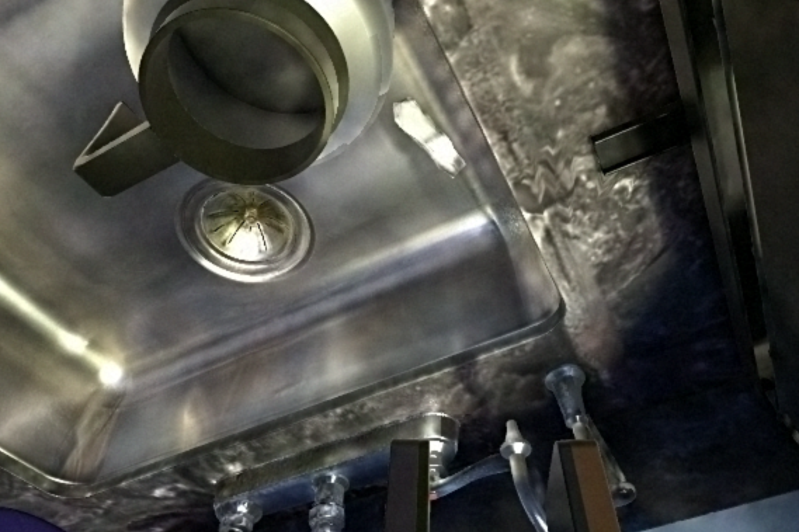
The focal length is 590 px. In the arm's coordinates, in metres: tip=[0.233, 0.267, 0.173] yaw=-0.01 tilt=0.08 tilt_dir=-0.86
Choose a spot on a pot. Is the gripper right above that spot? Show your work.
Pot: at (309, 10)
Going straight down, the gripper lands at: (429, 15)
Offset right in the image ≈ -0.063 m
Offset up in the image ≈ -0.001 m
Image right, in the arm's axes = (cos(yaw), sin(yaw)) = (cos(-0.01), sin(-0.01)) = (1.000, -0.010)
Image up, in the arm's axes = (-sin(yaw), cos(yaw)) = (0.010, 1.000)
Move = offset right × image right + offset up × image up = -0.063 × (1.000, -0.010) + (-0.001) × (0.010, 1.000) = (-0.063, 0.000) m
Goal = tip + move = (0.233, 0.267) + (-0.063, 0.000) = (0.170, 0.267) m
Length of the move = √((-0.063)² + 0.000²) = 0.063 m
Lined up (within 0.02 m)? 0.063 ≥ 0.02, so no
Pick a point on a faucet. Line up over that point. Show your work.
Faucet: at (348, 454)
Going straight down, the gripper lands at: (429, 15)
Offset right in the image ≈ -0.073 m
Offset up in the image ≈ -0.371 m
Image right, in the arm's axes = (cos(yaw), sin(yaw)) = (cos(-0.01), sin(-0.01)) = (1.000, -0.010)
Image up, in the arm's axes = (-sin(yaw), cos(yaw)) = (0.010, 1.000)
Move = offset right × image right + offset up × image up = -0.073 × (1.000, -0.010) + (-0.371) × (0.010, 1.000) = (-0.077, -0.370) m
Goal = tip + move = (0.233, 0.267) + (-0.077, -0.370) = (0.156, -0.103) m
Length of the move = √((-0.077)² + (-0.370)²) = 0.378 m
Already lined up (within 0.02 m)? 0.378 ≥ 0.02, so no
